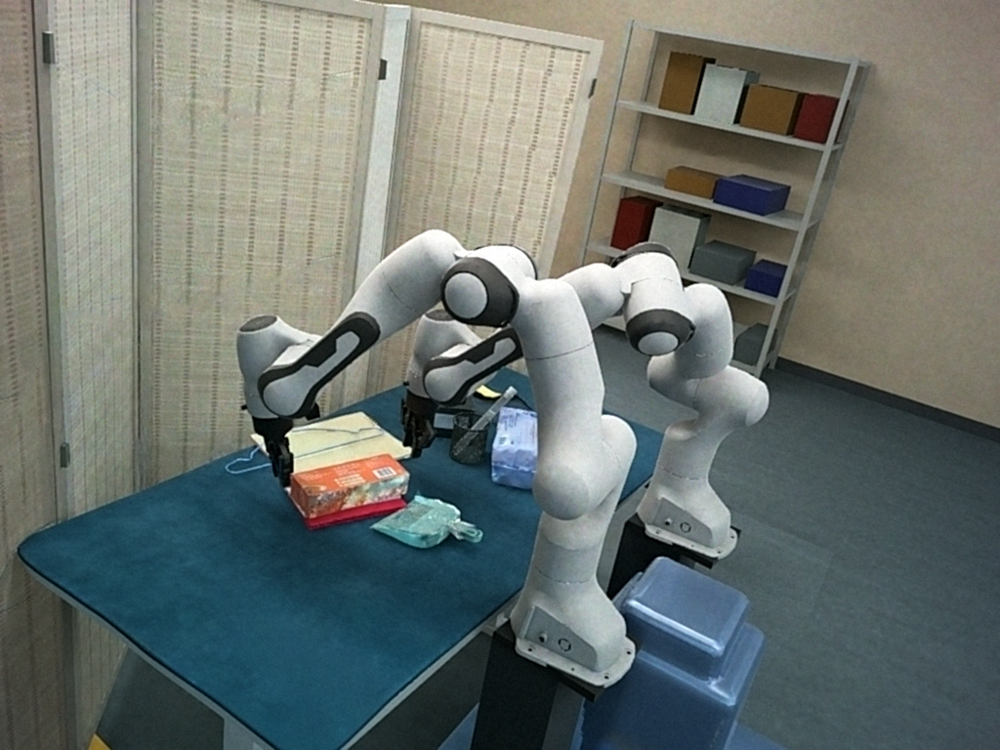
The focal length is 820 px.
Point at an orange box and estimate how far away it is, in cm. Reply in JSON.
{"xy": [380, 470], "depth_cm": 172.4}
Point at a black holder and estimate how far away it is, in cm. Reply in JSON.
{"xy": [475, 445], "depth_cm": 191.2}
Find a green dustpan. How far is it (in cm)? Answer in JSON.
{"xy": [426, 519], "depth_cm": 163.2}
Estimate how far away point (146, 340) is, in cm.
193.4
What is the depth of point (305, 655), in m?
1.309
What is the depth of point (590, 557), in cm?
133.3
